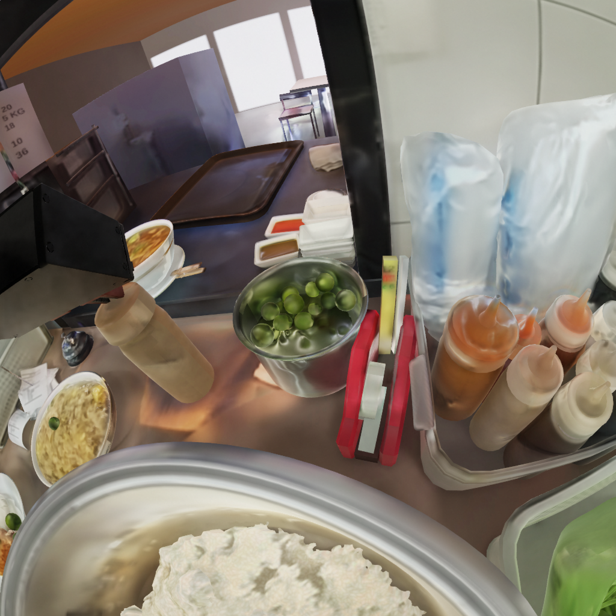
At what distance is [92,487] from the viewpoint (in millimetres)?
180

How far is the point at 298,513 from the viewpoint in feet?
0.544

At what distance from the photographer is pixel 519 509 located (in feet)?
0.530

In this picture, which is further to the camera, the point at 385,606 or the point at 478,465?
the point at 478,465

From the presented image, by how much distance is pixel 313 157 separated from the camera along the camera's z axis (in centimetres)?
80.4

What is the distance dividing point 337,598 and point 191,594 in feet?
0.447

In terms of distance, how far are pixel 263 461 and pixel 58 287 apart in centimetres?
16.0

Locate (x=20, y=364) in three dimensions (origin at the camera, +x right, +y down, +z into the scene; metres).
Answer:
(-0.648, 0.127, 0.486)

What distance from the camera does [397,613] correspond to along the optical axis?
182 millimetres

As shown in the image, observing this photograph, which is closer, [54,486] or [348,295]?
[54,486]

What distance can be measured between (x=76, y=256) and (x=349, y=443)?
282mm

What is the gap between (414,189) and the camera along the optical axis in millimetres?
259

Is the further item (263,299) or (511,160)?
(263,299)

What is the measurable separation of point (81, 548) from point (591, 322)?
0.533m

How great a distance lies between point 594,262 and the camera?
9.61 inches

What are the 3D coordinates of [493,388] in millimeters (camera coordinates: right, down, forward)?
(171, 75, 247)

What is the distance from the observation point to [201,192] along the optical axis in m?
0.812
